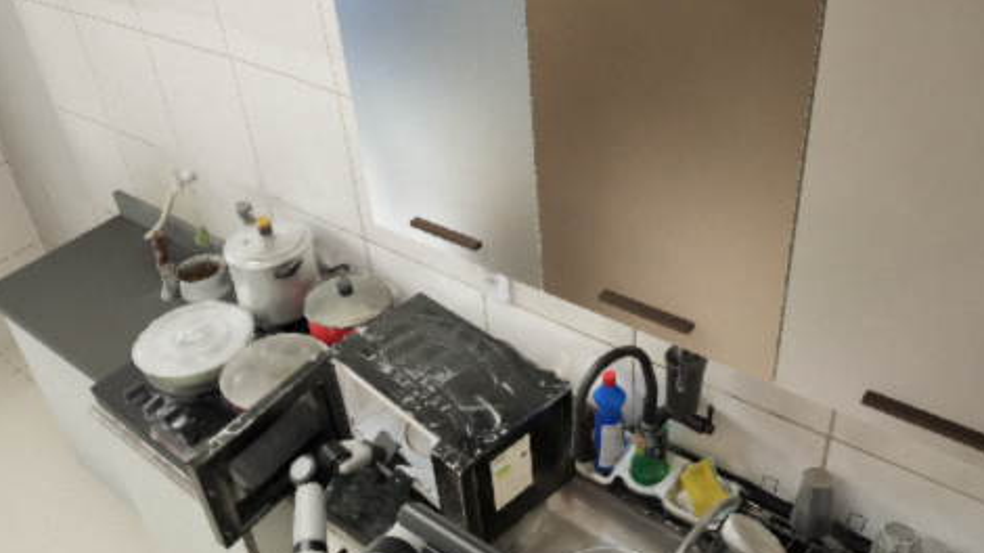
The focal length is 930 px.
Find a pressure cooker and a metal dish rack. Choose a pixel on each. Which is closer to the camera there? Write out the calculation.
Pressure cooker: at (277, 288), depth ≈ 233.9 cm
Metal dish rack: at (702, 526), depth ≈ 166.0 cm
Comparison: 166.0 < 233.9
Answer: metal dish rack
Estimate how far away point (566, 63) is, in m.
1.239
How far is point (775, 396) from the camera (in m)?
1.685
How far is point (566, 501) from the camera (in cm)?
205.9
